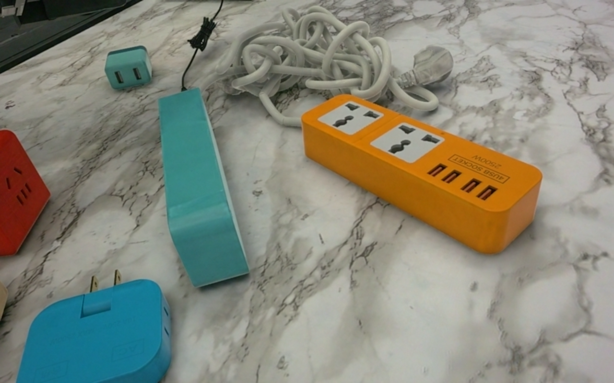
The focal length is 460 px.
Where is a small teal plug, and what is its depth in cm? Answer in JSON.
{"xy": [118, 73], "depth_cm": 46.7}
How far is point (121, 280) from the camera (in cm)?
26.8
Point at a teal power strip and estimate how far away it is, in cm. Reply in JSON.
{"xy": [209, 223], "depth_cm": 22.7}
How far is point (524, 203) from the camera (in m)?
0.244
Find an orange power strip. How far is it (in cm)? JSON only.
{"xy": [481, 197], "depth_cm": 24.3}
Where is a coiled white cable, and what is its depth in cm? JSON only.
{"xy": [434, 61], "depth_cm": 37.9}
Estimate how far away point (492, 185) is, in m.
0.247
